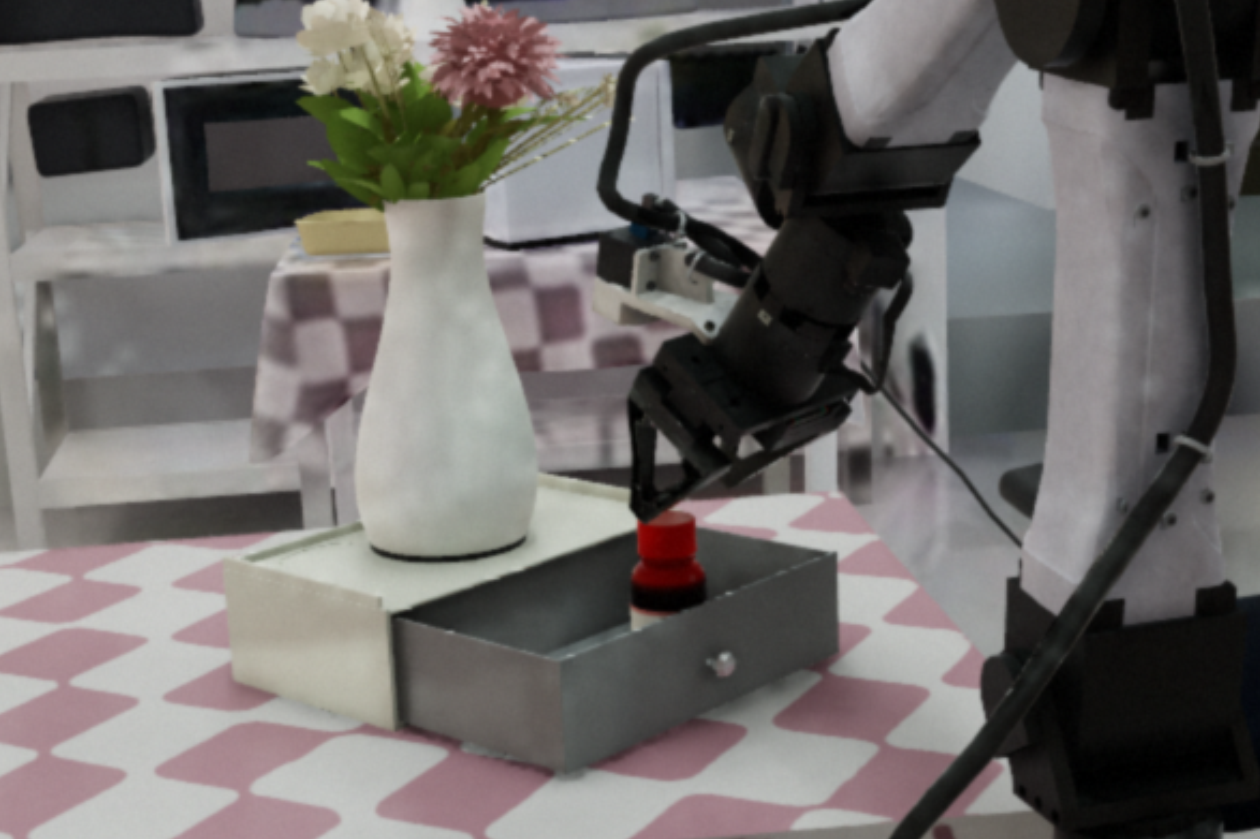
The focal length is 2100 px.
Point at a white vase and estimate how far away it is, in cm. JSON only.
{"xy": [432, 391], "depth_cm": 118.0}
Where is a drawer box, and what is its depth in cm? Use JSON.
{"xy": [378, 631], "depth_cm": 112.6}
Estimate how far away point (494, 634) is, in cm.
119.8
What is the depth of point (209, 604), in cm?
138.1
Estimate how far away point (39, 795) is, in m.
1.075
